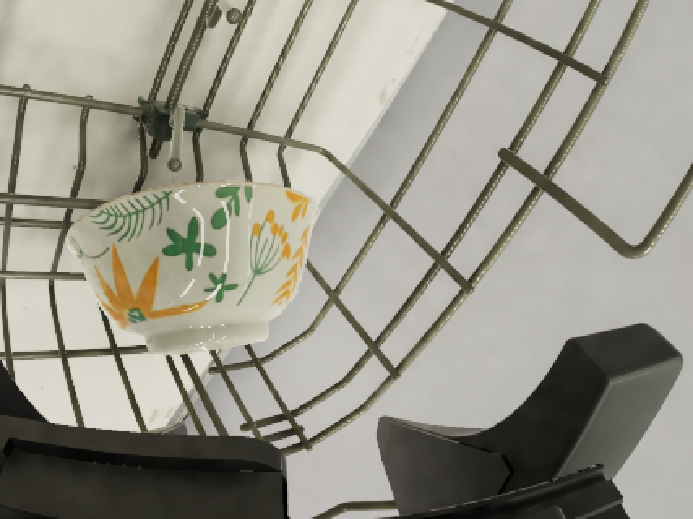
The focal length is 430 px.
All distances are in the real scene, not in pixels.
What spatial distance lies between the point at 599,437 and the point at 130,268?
5.88 inches

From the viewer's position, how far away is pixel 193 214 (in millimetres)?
144

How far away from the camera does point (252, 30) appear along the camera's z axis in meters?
0.210

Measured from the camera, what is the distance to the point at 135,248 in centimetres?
14.2

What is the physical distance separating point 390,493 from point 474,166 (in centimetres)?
25.5

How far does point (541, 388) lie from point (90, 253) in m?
0.160

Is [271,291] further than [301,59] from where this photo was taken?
No

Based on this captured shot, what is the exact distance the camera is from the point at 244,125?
0.824 feet

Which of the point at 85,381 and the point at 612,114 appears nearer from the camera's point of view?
the point at 612,114

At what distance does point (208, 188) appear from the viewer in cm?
14.4

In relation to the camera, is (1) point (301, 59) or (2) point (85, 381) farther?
(2) point (85, 381)

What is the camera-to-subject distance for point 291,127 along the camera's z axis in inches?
9.09

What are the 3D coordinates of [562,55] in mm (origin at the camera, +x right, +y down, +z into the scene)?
(94, -82, 153)

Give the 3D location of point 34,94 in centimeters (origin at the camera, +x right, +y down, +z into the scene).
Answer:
(-12.4, -6.5, 13.1)

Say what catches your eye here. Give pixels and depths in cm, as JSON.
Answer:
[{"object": "white bowl", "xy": [234, 242], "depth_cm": 15.2}]

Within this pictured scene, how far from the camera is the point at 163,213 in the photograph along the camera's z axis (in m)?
0.141

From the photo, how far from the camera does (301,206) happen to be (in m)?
0.177

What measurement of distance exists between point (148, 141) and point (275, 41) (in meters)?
0.094
